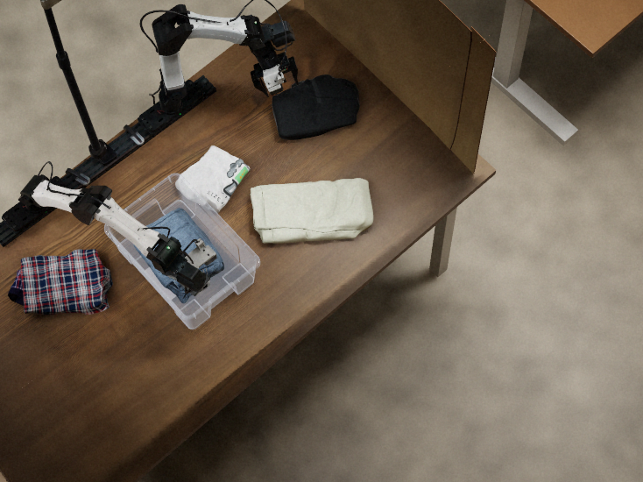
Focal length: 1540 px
> Pick the farther one: the spot at pixel <88, 143> or the folded black cloth near <316, 117>.
The spot at pixel <88, 143>.
> Pick the farther one: the spot at pixel <457, 44> or the spot at pixel <612, 305>.
The spot at pixel <612, 305>.
> How far off is the folded black cloth near <316, 117> from the folded cream trousers near <321, 219>, in metres?
Approx. 0.33 metres.
> Distance of the folded cream trousers near <321, 219> from the lens, in metres?
Approx. 4.48 metres.
> What is the depth value of the spot at pixel <323, 116>, in metres?
Approx. 4.61 metres.
> Find the distance between the spot at pixel <360, 133> and the camera. (Unit: metres)
Approx. 4.63 metres.
